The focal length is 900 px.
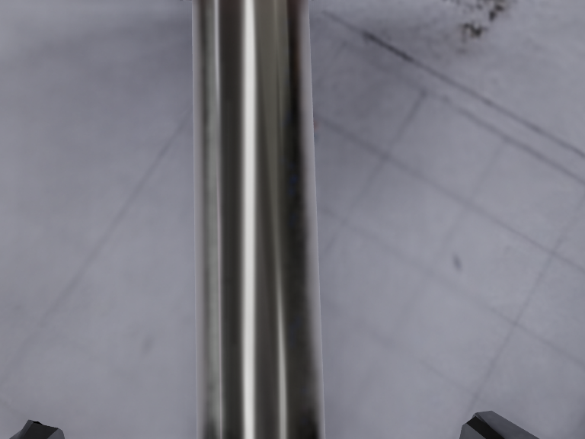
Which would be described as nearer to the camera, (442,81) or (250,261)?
(250,261)

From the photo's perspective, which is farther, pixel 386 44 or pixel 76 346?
pixel 386 44

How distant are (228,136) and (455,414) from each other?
10.3 cm

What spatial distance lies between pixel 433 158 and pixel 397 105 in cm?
1.6

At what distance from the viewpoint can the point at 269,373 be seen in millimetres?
127

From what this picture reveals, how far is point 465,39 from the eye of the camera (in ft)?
0.750

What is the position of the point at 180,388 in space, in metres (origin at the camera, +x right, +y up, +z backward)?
(-0.026, -0.039, -0.205)

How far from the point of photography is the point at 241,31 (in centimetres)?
13.7

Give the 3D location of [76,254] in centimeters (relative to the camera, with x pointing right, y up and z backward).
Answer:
(-5.1, -0.8, -21.2)

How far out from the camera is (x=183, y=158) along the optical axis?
0.716ft

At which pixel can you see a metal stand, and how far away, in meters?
[234,218], 0.131 meters

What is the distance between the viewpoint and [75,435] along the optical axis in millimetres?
202

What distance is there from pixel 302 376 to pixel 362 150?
0.332 ft

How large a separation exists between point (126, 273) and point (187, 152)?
0.108 ft

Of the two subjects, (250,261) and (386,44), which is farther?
(386,44)

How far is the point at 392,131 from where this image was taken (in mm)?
222

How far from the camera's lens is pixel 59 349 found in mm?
206

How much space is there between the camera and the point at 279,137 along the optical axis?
134 mm
